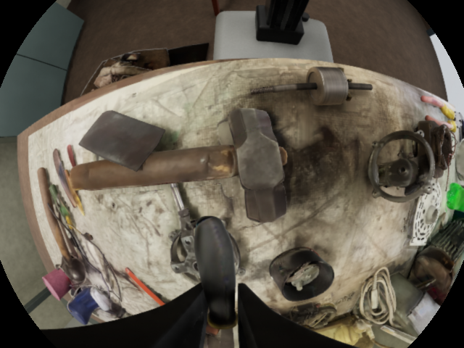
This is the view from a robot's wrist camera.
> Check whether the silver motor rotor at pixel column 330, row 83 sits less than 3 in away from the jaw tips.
no
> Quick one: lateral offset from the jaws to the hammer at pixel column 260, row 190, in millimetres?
30 mm to the right
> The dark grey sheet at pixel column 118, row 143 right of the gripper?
no
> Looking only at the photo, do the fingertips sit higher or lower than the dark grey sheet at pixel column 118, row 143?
lower
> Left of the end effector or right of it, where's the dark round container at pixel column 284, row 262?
right
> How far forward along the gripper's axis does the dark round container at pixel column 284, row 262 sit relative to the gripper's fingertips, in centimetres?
11.2 cm
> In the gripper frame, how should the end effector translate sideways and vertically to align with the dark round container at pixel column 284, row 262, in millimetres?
67 mm to the right, 49 mm down
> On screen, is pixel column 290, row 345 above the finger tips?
no
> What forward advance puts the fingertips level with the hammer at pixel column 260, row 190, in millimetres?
85 mm
